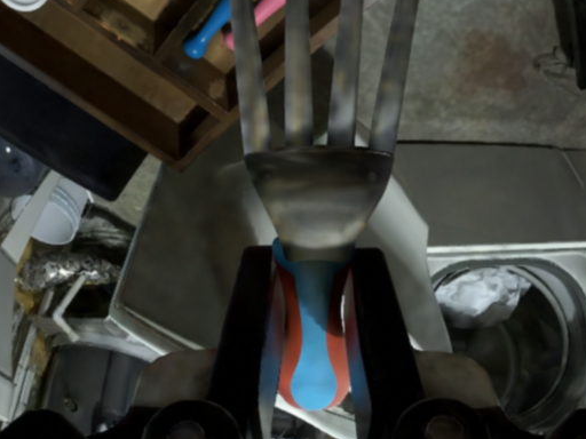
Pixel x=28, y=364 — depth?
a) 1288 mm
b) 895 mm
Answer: a) 1288 mm
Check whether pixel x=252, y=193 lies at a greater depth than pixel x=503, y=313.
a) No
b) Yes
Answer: a) No
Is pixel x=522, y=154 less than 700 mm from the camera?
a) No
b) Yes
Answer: a) No
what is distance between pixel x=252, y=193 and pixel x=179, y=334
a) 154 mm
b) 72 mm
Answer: a) 154 mm
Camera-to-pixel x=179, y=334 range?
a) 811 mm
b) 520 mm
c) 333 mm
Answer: c) 333 mm
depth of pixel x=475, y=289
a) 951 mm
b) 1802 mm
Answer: a) 951 mm
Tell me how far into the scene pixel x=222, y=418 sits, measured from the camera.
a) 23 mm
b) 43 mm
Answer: b) 43 mm
